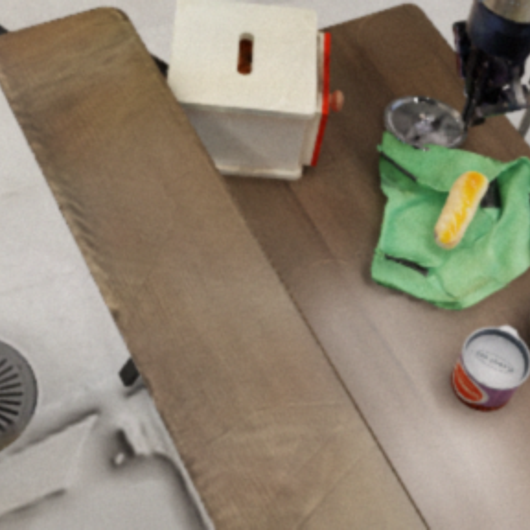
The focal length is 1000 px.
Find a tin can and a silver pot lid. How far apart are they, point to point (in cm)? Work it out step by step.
Tin can: at (492, 378), depth: about 93.4 cm
Silver pot lid: at (444, 126), depth: about 114.3 cm
Offset in the image plane: about 26.4 cm
Depth offset = 114.3 - 93.4 = 20.9 cm
Distance = sqrt(offset in the image plane^2 + depth offset^2) = sqrt(26.4^2 + 20.9^2) = 33.7 cm
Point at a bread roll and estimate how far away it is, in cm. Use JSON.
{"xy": [448, 236], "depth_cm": 103.1}
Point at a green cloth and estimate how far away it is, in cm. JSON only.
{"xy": [510, 245], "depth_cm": 106.9}
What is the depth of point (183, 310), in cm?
83.9
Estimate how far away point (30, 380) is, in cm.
168.9
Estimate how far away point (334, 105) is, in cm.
107.9
